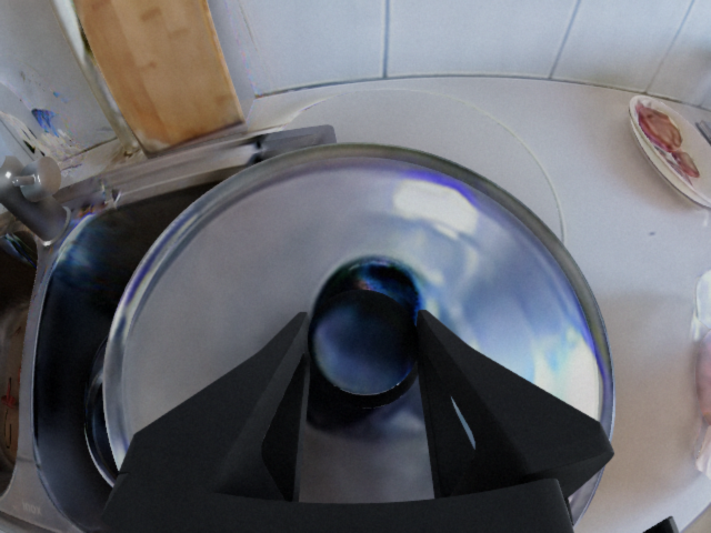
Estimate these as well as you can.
the steel bowl seen at (92,452) L-R distance from jaws	left: 0.266m
the steel bowl seen at (92,452) offset from fingertips along pointing direction	0.011m
the wooden cutting board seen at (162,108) horizontal side vs hand	left
